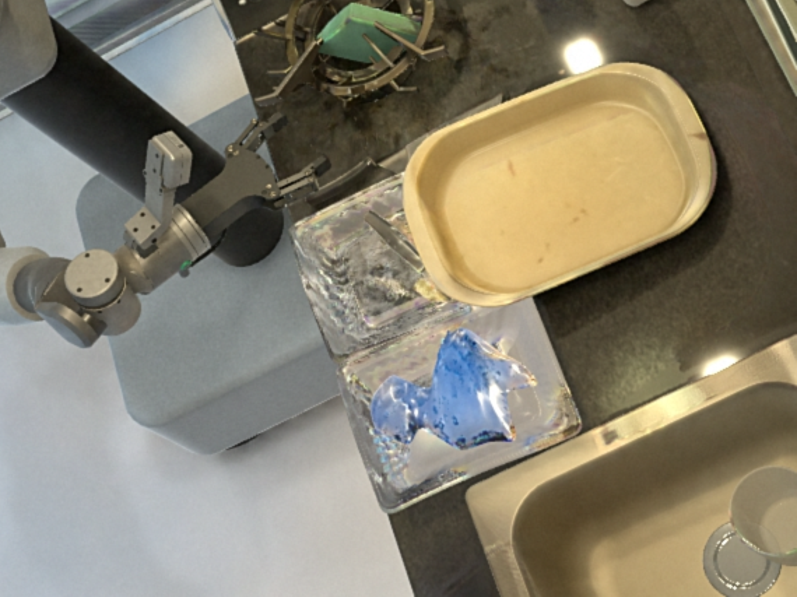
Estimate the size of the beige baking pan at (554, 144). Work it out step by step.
Real size: about 32.7 cm
Edge pixels: (414, 242), (701, 122)
Size in the image = sqrt((701 - 414)^2 + (242 - 122)^2) = 311 px
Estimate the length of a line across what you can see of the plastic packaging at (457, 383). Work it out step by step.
Real size: about 11.3 cm
Edge pixels: (436, 436), (477, 335)
Size in the image = sqrt((477 - 436)^2 + (436 - 335)^2) = 109 px
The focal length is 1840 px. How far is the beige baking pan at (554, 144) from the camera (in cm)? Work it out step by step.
Depth = focal length * real size / size in the image = 1840 * 32.7 / 311 = 193.5 cm
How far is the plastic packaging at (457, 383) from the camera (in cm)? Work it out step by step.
Depth = focal length * real size / size in the image = 1840 * 11.3 / 109 = 190.8 cm
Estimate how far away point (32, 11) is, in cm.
227.7
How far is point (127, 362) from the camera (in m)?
2.929
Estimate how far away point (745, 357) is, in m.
1.846
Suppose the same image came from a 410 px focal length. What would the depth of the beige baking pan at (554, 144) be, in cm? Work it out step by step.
Depth = focal length * real size / size in the image = 410 * 32.7 / 311 = 43.1 cm
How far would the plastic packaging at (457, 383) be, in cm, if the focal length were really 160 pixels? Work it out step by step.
Depth = focal length * real size / size in the image = 160 * 11.3 / 109 = 16.6 cm
